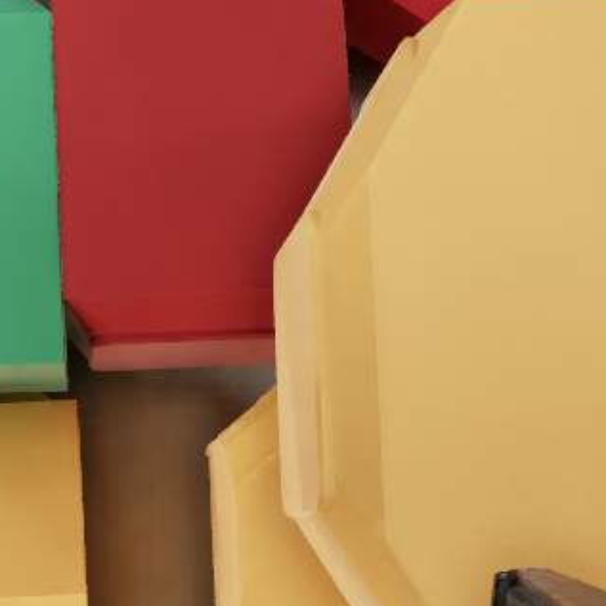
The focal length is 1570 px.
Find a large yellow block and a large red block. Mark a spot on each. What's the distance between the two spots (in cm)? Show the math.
Large yellow block: at (509, 402), depth ≈ 13.0 cm
Large red block: at (171, 224), depth ≈ 16.5 cm
Difference across the image ≈ 3.0 cm
Depth difference = 16.5 - 13.0 = 3.5 cm
Total distance = √(difference across the image² + depth difference²) = √(3.0² + 3.5²) = 4.6 cm
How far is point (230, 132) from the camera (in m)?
0.167
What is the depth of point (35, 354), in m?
0.162
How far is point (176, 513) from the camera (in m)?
0.190
